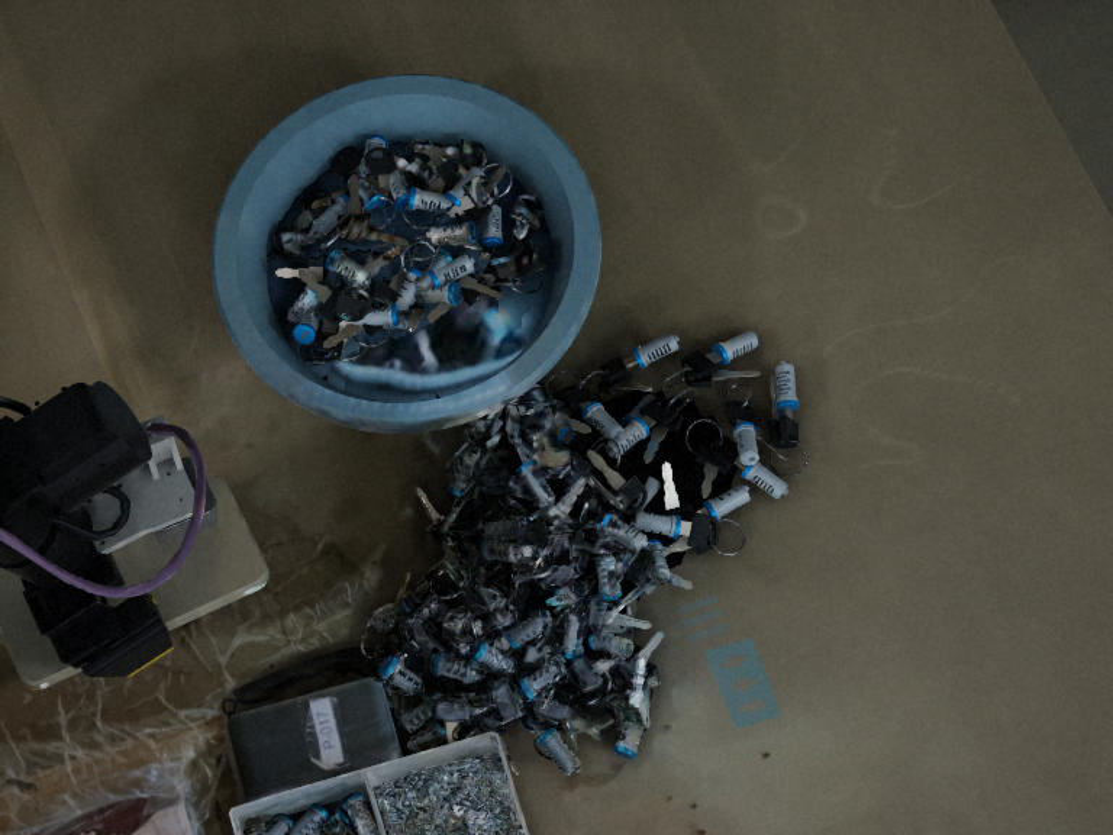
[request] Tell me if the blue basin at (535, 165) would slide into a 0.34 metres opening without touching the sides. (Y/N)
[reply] Y
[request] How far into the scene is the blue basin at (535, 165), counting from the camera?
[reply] 2.32 metres
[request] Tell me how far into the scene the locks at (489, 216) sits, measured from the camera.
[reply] 2.30 metres
